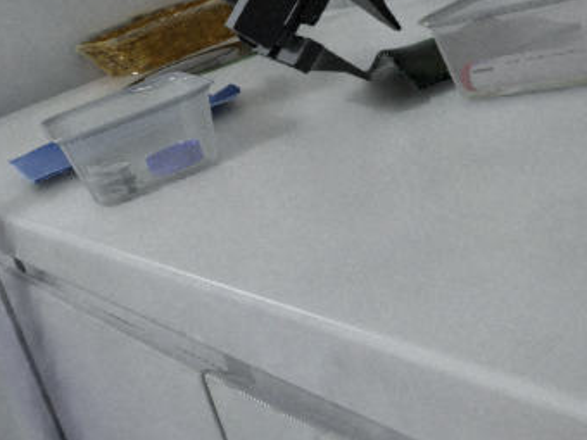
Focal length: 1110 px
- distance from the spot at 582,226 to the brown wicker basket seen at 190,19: 117 centimetres.
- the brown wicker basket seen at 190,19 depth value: 152 centimetres.
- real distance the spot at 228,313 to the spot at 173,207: 19 centimetres.
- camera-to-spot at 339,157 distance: 64 centimetres.
